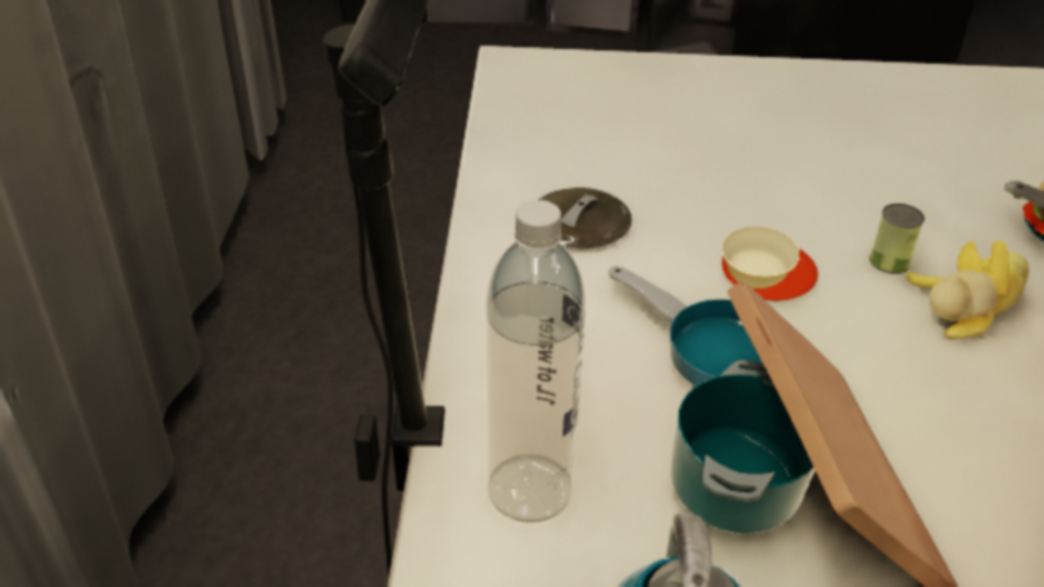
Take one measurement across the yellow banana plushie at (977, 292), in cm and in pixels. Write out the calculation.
True span: about 7.5 cm
Edge pixels: (959, 254), (991, 321)
Span in the image = sqrt((991 - 959)^2 + (321 - 254)^2) = 74 px
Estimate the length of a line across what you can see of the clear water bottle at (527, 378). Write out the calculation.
True span: about 7.1 cm
Edge pixels: (486, 378), (580, 378)
Span in the image = 580 - 486 = 94 px
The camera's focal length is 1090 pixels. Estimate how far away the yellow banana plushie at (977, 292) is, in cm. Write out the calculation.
Distance from the camera = focal length * true span / span in the image = 1090 * 7.5 / 74 = 110.5 cm
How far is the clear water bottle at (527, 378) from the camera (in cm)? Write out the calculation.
Distance from the camera = focal length * true span / span in the image = 1090 * 7.1 / 94 = 82.3 cm
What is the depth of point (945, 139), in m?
1.39
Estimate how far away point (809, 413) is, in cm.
82.5
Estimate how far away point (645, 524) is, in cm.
91.4
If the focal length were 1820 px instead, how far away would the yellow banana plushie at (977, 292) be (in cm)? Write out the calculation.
Distance from the camera = focal length * true span / span in the image = 1820 * 7.5 / 74 = 184.5 cm
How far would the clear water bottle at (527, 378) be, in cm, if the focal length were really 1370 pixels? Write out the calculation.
Distance from the camera = focal length * true span / span in the image = 1370 * 7.1 / 94 = 103.5 cm
